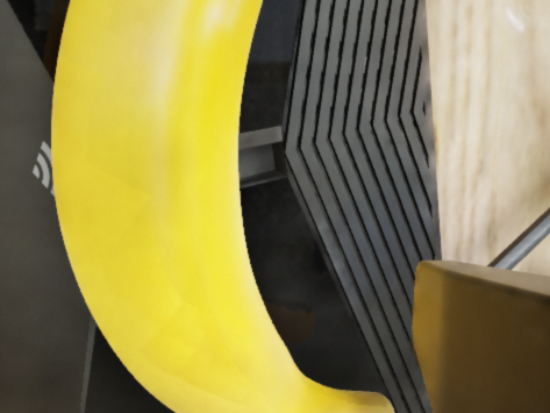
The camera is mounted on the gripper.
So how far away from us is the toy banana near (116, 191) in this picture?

Around 6.7 inches.

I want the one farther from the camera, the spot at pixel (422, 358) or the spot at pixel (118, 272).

The spot at pixel (118, 272) is more distant.

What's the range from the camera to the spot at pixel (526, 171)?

Roughly 11.9 inches from the viewpoint.

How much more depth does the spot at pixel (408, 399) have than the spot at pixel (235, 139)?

3.1 inches behind.

